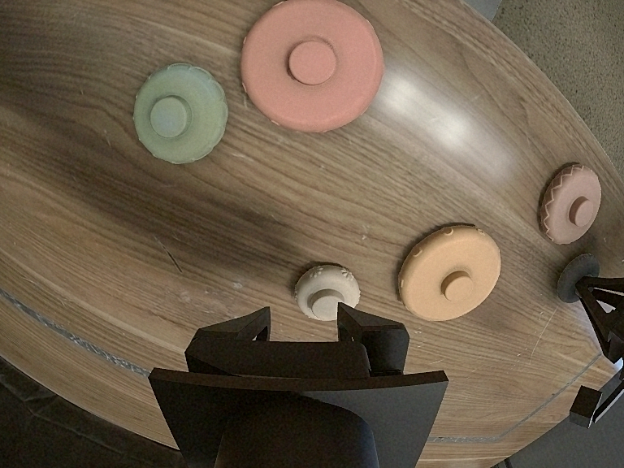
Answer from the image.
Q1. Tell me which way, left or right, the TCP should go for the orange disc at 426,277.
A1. right

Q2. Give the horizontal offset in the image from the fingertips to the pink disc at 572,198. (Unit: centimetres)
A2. 22.5cm to the right

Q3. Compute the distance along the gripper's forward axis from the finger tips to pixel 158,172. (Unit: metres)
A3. 0.037m

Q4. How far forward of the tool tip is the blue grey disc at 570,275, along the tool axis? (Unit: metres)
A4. 0.041m

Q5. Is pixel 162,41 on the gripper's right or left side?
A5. left

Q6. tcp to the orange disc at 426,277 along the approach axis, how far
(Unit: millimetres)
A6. 37mm

